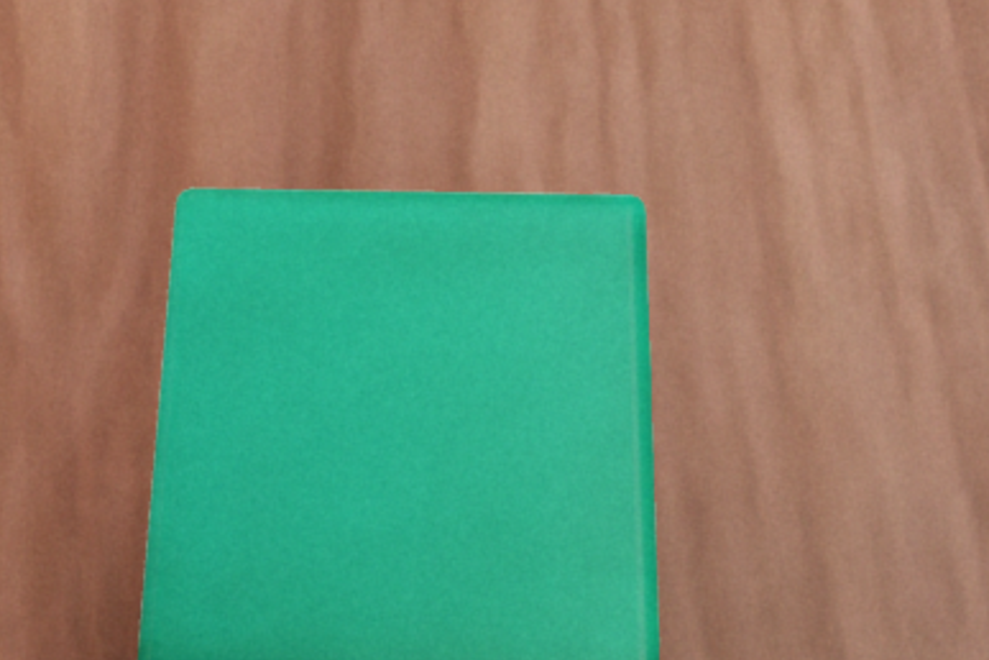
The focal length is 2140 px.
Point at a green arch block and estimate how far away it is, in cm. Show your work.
Pixel: (440, 574)
Edge pixels: (153, 475), (654, 475)
Span in pixels = 654 - 153 = 501 px
True span: about 2.9 cm
Distance from the camera = focal length * true span / span in pixels = 2140 * 2.9 / 501 = 12.4 cm
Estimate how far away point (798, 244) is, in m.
0.196
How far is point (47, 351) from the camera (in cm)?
19.1
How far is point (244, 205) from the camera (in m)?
0.131
